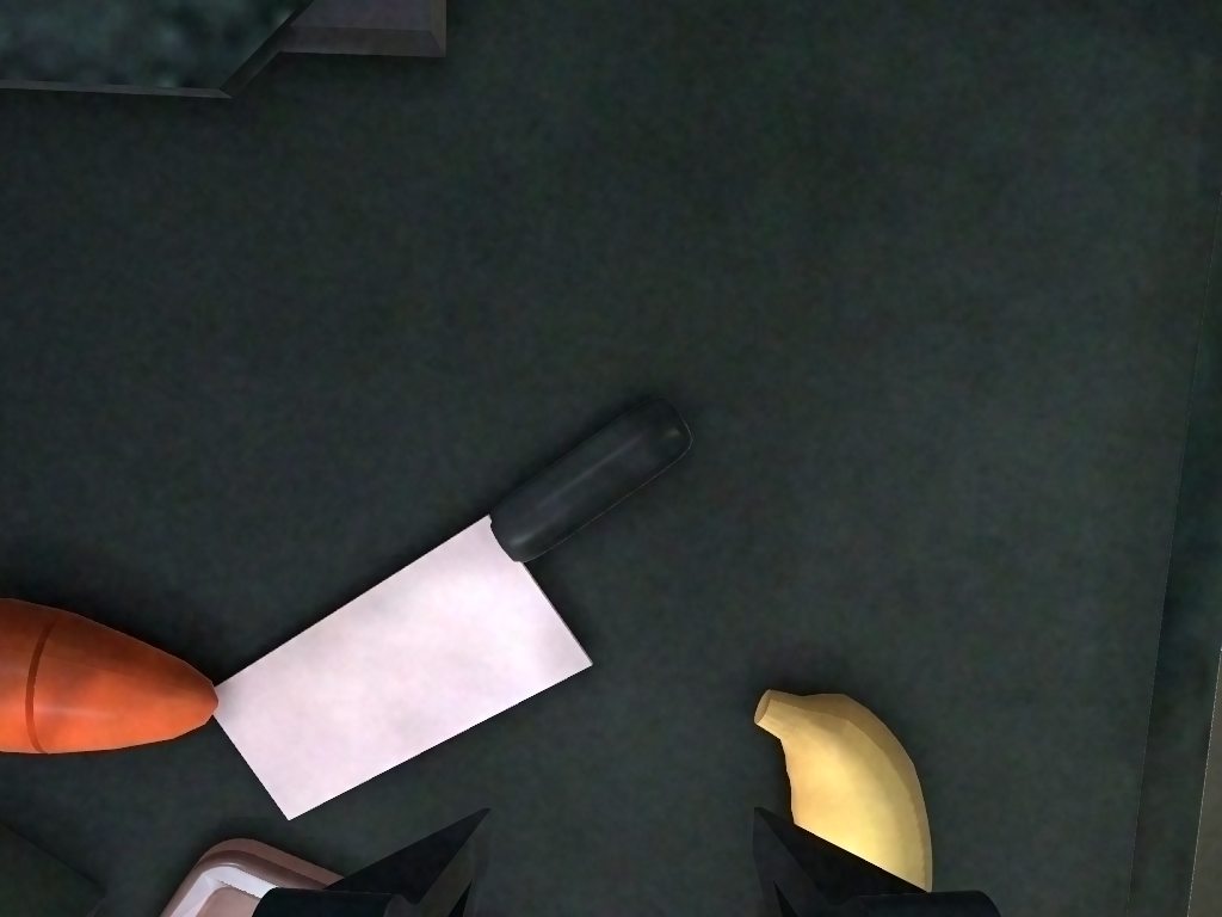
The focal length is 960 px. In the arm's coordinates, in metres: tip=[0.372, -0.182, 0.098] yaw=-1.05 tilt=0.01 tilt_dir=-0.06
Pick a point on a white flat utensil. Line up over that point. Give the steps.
White flat utensil: pixel (345, 695)
Spot straight below the gripper: (617, 698)
Error right in the image ≈ -0.079 m
Error up in the image ≈ 0.004 m
Image right, in the arm's axes = (cos(yaw), sin(yaw)) = (cos(-1.05), sin(-1.05)) = (0.498, -0.867)
Image up, in the arm's axes = (-sin(yaw), cos(yaw)) = (0.867, 0.498)
Move = error right * image right + error up * image up = -0.079 * (0.498, -0.867) + 0.004 * (0.867, 0.498) = (-0.036, 0.070) m
New position = tip + move = (0.372, -0.182) + (-0.036, 0.070) = (0.336, -0.112) m
Distance to move = sqrt((-0.036)^2 + 0.070^2) = 0.079 m
Lined up before moving (within 0.02 m)? 0.079 >= 0.02, so no
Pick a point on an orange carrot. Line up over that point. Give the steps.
Orange carrot: pixel (137, 696)
Spot straight below the gripper: (617, 698)
Error right in the image ≈ -0.129 m
Error up in the image ≈ 0.012 m
Image right, in the arm's axes = (cos(yaw), sin(yaw)) = (cos(-1.05), sin(-1.05)) = (0.498, -0.867)
Image up, in the arm's axes = (-sin(yaw), cos(yaw)) = (0.867, 0.498)
Move = error right * image right + error up * image up = -0.129 * (0.498, -0.867) + 0.012 * (0.867, 0.498) = (-0.054, 0.118) m
New position = tip + move = (0.372, -0.182) + (-0.054, 0.118) = (0.318, -0.064) m
Distance to move = sqrt((-0.054)^2 + 0.118^2) = 0.130 m
Lined up before moving (within 0.02 m)? 0.130 >= 0.02, so no
